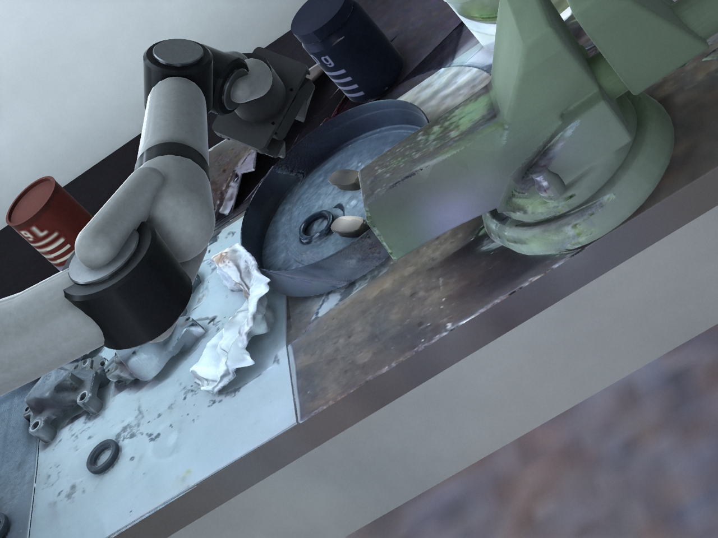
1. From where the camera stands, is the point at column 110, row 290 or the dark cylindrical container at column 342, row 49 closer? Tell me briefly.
Should be the point at column 110, row 290.
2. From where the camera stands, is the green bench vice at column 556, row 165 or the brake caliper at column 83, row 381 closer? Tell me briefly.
Should be the green bench vice.
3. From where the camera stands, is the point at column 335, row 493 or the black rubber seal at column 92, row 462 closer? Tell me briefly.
Should be the black rubber seal at column 92, row 462.
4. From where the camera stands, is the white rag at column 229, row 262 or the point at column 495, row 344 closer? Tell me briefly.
Should be the white rag at column 229, row 262.
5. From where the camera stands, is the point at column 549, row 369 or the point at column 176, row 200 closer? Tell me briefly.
Should be the point at column 176, row 200.
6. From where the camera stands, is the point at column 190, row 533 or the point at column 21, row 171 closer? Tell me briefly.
Should be the point at column 21, row 171.
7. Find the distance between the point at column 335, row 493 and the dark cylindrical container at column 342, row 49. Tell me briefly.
Best guess: 3.7 ft.
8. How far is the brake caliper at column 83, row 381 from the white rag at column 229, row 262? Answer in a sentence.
It comes to 0.8 ft.
